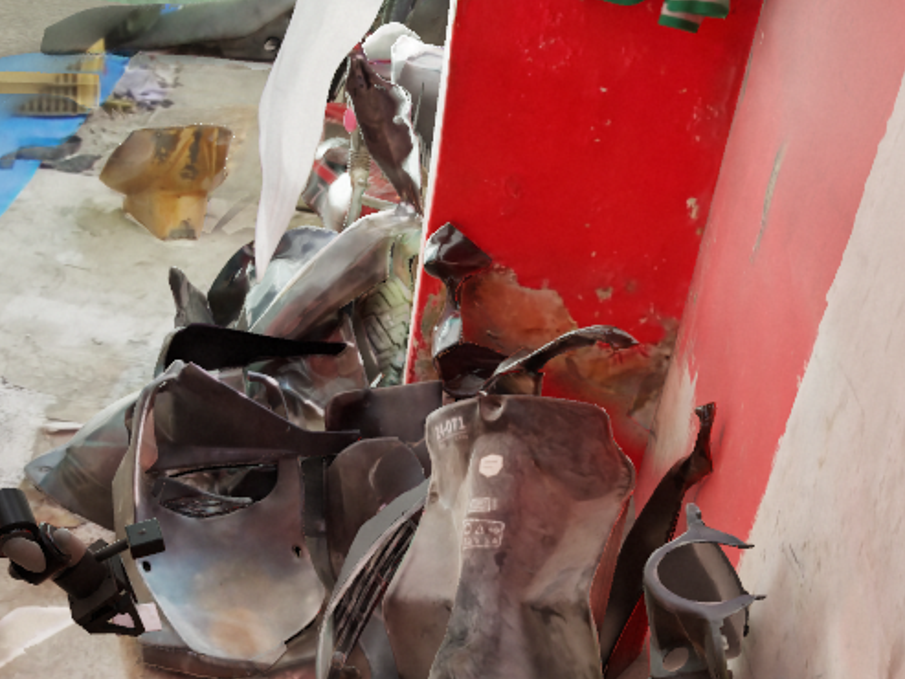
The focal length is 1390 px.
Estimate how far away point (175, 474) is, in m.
2.136
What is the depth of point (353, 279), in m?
2.293
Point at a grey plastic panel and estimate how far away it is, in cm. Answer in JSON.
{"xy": [469, 599], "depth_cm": 174.4}
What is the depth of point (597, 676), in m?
1.673
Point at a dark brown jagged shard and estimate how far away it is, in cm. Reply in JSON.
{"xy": [375, 120], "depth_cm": 230.2}
